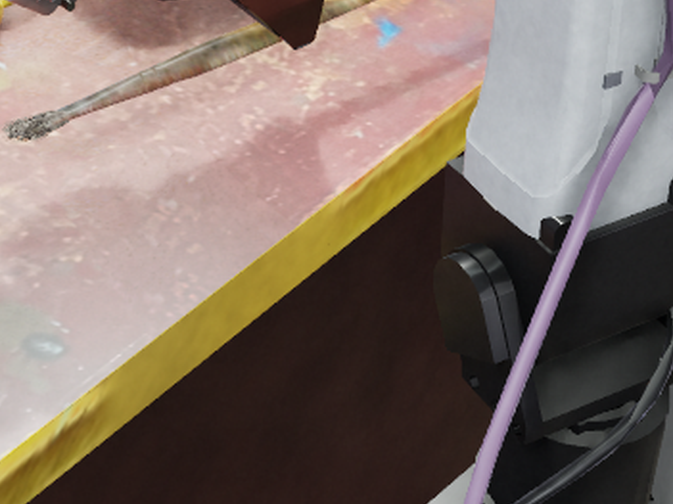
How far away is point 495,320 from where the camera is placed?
875mm

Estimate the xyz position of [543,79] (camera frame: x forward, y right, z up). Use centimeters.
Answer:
(83.3, 6.8, 5.6)

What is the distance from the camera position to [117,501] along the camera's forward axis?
121.4cm

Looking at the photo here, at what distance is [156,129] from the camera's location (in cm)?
112.7

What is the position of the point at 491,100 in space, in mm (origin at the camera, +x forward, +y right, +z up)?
(861, 52, 51)

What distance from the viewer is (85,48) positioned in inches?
46.00

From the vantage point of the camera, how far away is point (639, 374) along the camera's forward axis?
2.983ft

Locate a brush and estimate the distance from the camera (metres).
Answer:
(255, 35), 1.107 metres

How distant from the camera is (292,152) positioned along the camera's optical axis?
112.2cm

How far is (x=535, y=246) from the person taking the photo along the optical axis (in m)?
0.857

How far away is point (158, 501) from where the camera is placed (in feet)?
4.098
